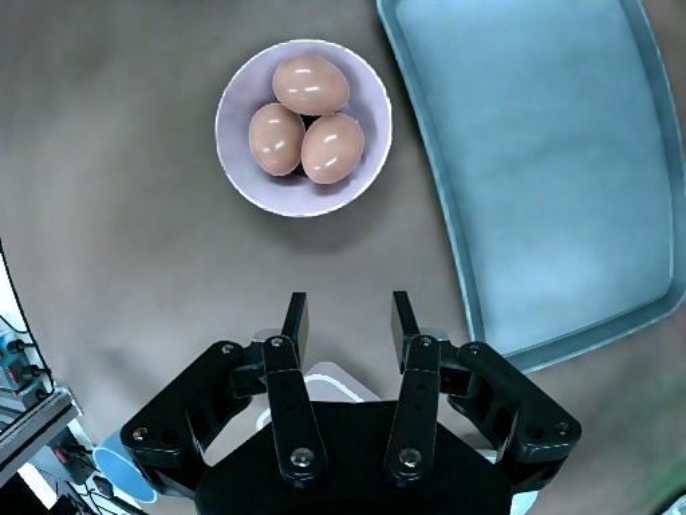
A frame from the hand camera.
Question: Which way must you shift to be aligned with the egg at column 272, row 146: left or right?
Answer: left

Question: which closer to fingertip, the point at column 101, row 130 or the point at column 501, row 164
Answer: the point at column 501, row 164

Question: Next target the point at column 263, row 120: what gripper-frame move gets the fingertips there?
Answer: left: 56 millimeters / up: 93 millimeters / forward: 80 millimeters

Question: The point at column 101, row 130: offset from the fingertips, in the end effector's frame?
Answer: left: 248 millimeters / up: 105 millimeters / forward: 150 millimeters

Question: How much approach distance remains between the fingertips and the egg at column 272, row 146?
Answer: about 77 millimeters

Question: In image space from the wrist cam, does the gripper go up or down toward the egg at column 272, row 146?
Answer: up

